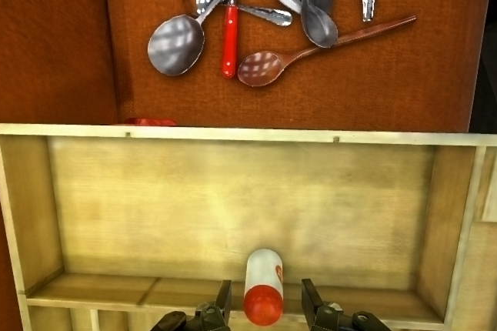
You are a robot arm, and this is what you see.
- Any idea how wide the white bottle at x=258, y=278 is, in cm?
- Roughly 2.8 cm.
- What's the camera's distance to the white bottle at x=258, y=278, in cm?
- 16.0 cm or so.
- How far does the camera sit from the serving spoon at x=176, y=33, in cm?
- 27.6 cm, roughly.
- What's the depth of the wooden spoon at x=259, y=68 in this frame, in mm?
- 281 mm or so.
